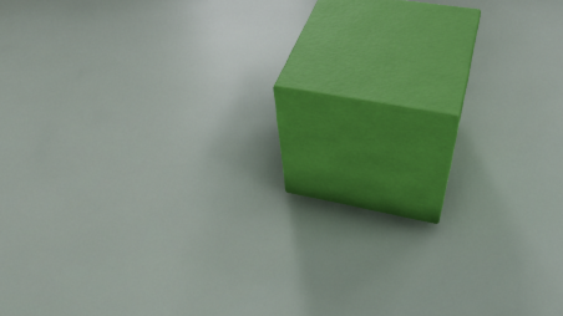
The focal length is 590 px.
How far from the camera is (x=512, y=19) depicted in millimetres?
172

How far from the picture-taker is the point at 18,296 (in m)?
0.121

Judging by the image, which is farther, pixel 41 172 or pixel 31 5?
pixel 31 5

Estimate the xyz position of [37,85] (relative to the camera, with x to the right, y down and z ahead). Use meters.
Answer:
(-0.070, -0.021, 0.168)

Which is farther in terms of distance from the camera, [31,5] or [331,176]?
[31,5]

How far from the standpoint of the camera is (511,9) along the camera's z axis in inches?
6.89

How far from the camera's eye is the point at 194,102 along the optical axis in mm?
158

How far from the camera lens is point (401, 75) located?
0.362 feet

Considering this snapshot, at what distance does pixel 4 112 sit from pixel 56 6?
51 millimetres

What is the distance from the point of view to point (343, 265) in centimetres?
12.0

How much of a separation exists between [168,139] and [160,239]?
31 mm

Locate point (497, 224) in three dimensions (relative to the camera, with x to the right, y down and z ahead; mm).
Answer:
(46, 14, 124)

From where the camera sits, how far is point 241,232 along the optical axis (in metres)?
0.128

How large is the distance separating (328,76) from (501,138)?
0.054 metres

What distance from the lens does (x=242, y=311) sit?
11.5 centimetres

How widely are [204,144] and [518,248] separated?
0.076 meters

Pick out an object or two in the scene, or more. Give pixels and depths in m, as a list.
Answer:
- green block (375,70): 0.112 m

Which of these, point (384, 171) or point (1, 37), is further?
point (1, 37)
